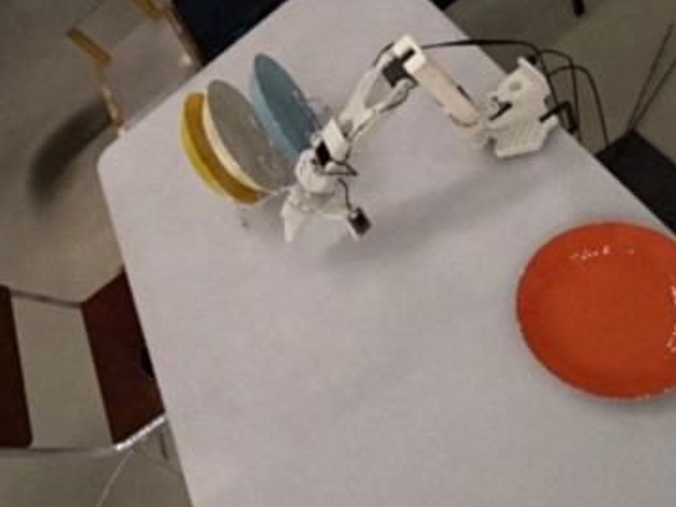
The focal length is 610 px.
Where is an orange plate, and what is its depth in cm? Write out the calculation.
Position in the image: (614, 302)
Edge pixels: (618, 222), (618, 398)
Apparent size = 398 - 222 = 176 px
Real size ≈ 19.8 cm
Distance from the camera = focal length · real size / apparent size = 610 · 19.8 / 176 = 68.6 cm
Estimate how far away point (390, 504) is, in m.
0.73
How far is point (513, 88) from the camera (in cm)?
80.8
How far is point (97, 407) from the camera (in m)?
1.95
